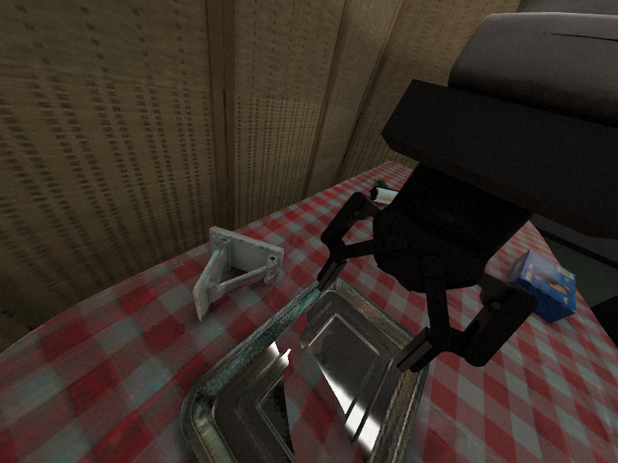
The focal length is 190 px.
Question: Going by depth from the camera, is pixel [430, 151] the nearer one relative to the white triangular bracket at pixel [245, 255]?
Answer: Yep.

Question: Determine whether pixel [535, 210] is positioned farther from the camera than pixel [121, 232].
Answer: Nope.

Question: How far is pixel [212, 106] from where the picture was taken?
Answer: 0.468 m.

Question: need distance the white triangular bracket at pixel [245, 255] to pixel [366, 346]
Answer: 0.214 m.

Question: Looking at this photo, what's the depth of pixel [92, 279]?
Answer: 0.475 m.

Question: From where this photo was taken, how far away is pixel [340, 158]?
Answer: 1.349 m.

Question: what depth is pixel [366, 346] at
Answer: 0.267 m.

